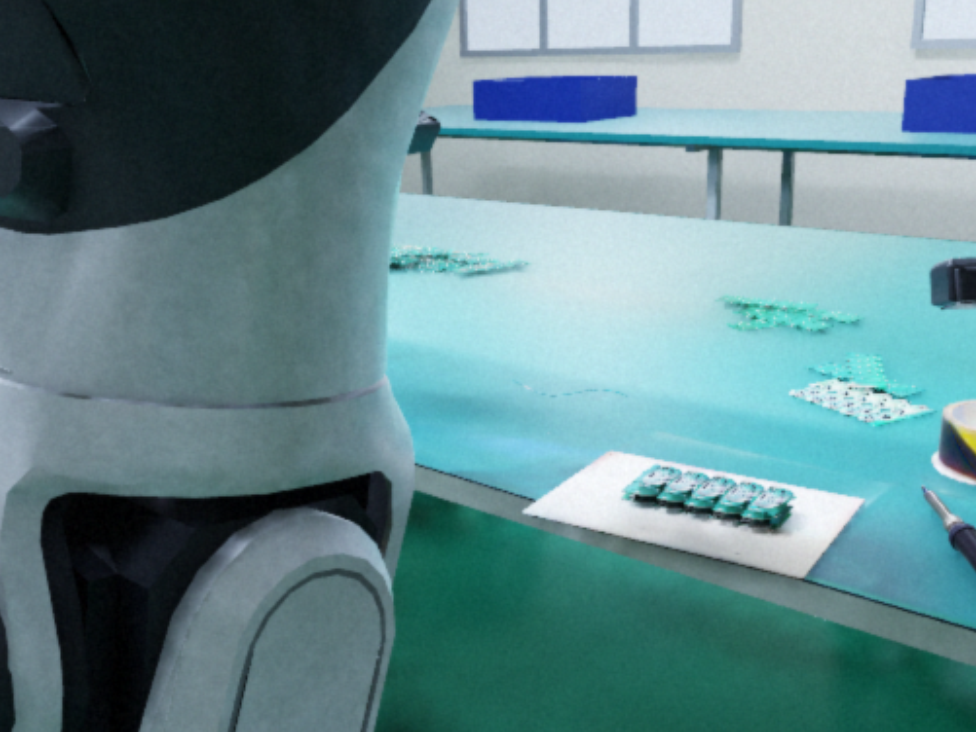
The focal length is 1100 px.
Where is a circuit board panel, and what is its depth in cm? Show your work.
Position in the image: (772, 501)
Edges: (645, 473), (788, 500)
Size in the image = √((788 - 645)² + (500 - 473)²) = 146 px
Actual size ≈ 10.6 cm
Distance from the camera = focal length × actual size / size in the image = 1100 × 10.6 / 146 = 79.9 cm
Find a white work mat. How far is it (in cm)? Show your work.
Position in the image: (678, 528)
Edges: (557, 486), (833, 539)
Size in the image = √((833 - 557)² + (539 - 486)²) = 281 px
Actual size ≈ 20.3 cm
Distance from the camera = focal length × actual size / size in the image = 1100 × 20.3 / 281 = 79.5 cm
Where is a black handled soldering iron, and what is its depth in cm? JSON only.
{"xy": [963, 532], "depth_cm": 70.0}
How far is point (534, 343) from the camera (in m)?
1.226
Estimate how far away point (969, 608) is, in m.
0.642
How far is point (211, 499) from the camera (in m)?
0.531
